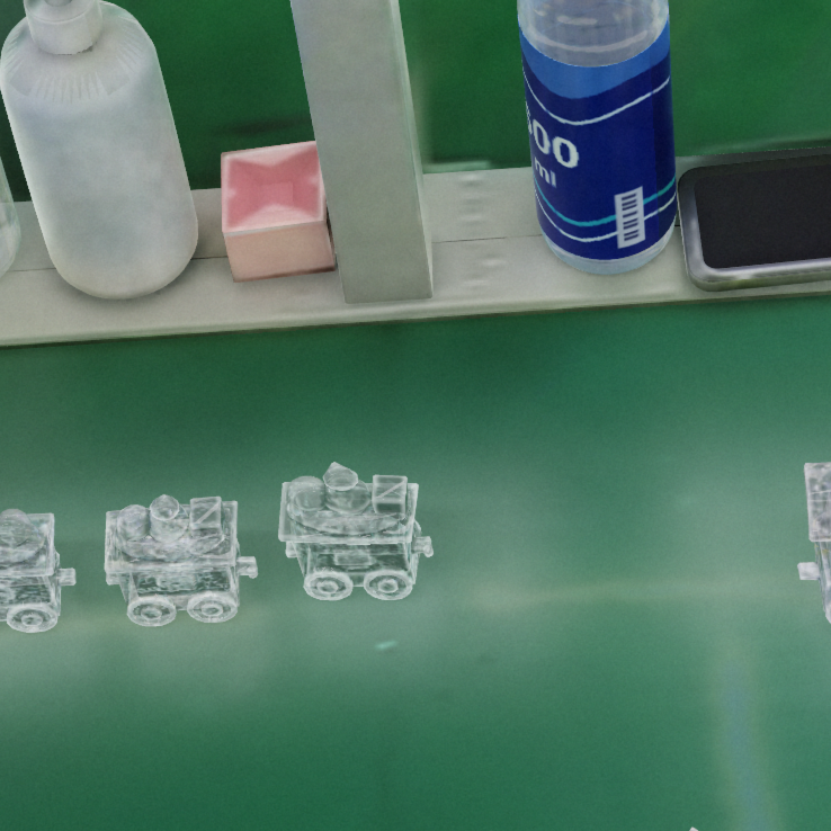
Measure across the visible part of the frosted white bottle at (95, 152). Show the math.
True span ≈ 6.9 cm
Edges: (23, 171), (176, 133)
Span in the image = sqrt((176 - 23)^2 + (171 - 133)^2) = 158 px
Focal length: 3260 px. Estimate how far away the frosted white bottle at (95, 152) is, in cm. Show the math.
Distance = focal length * true span / span in the image = 3260 * 6.9 / 158 = 142.4 cm
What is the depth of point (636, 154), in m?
1.44
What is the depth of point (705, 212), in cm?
151.6
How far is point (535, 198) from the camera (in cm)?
149.8
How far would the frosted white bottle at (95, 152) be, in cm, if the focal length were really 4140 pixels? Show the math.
Distance = focal length * true span / span in the image = 4140 * 6.9 / 158 = 180.8 cm
